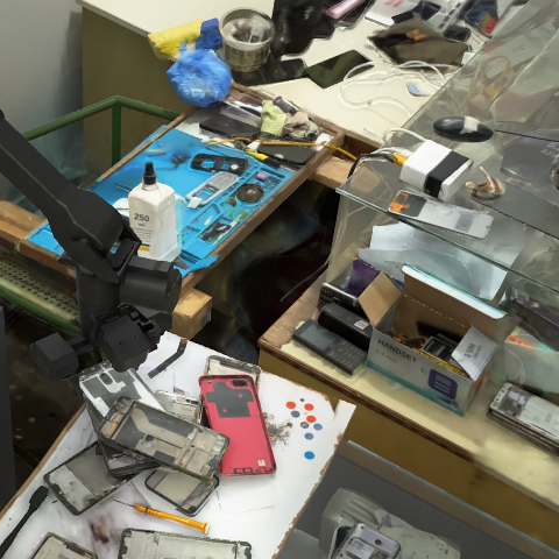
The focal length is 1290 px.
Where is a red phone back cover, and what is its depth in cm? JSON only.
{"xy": [248, 429], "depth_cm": 169.7}
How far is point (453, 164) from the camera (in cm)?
218.0
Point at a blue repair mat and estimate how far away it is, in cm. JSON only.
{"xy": [170, 171], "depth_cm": 264.2}
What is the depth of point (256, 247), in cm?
287.8
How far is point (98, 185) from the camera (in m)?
2.609
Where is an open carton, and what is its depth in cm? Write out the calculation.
Pixel: (469, 346)
Edges: (357, 301), (490, 367)
Span in the image = sqrt((490 - 357)^2 + (367 - 301)^2) = 148 px
Real span ≈ 24.3 cm
Distance = focal length * real span / span in the image = 1290 * 24.3 / 148 = 211.8 cm
